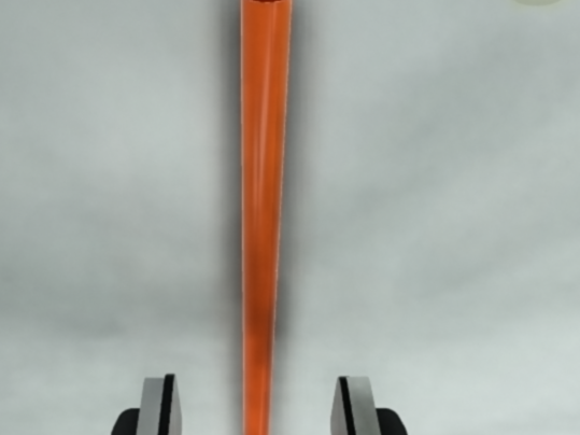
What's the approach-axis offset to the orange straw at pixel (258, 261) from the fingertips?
15 millimetres.
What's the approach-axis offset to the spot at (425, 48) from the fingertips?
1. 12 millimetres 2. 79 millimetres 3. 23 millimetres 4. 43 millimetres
3
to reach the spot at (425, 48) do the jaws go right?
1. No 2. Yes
2
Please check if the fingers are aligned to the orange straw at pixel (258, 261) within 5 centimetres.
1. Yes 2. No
1
